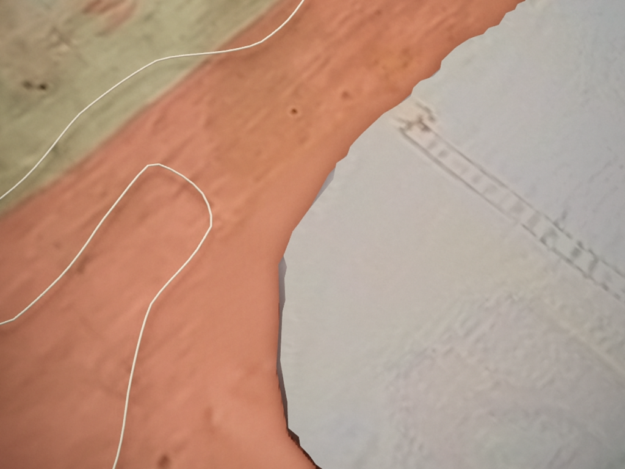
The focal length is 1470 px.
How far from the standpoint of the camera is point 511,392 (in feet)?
1.152

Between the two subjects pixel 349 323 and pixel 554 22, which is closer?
pixel 349 323

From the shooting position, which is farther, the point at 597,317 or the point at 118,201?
the point at 597,317

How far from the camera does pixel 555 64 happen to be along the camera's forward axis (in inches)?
15.77

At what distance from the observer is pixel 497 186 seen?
376 mm

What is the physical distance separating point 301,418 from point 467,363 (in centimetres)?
4.6

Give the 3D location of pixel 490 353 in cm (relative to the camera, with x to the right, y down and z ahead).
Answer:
(4.3, 2.9, 35.3)

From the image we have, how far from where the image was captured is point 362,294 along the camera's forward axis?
13.69 inches

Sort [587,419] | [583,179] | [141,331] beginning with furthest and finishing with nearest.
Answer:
[583,179] > [587,419] > [141,331]

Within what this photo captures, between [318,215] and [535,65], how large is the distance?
0.278 ft

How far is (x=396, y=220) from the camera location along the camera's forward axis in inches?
14.18

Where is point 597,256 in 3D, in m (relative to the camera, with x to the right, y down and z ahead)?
(0.073, 0.006, 0.377)

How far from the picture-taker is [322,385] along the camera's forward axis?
33.4 centimetres

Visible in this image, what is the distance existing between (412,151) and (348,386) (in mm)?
68

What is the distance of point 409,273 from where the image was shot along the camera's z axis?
1.164 feet

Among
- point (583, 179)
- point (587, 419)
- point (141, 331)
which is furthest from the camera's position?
point (583, 179)

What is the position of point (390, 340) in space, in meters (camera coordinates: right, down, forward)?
(0.018, 0.025, 0.345)

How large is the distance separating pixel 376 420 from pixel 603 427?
6.0cm

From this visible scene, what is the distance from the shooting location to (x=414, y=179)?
368 mm

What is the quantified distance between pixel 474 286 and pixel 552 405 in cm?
3.4

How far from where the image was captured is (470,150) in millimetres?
378

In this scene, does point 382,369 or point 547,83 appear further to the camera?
point 547,83

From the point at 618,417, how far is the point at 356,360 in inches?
2.73
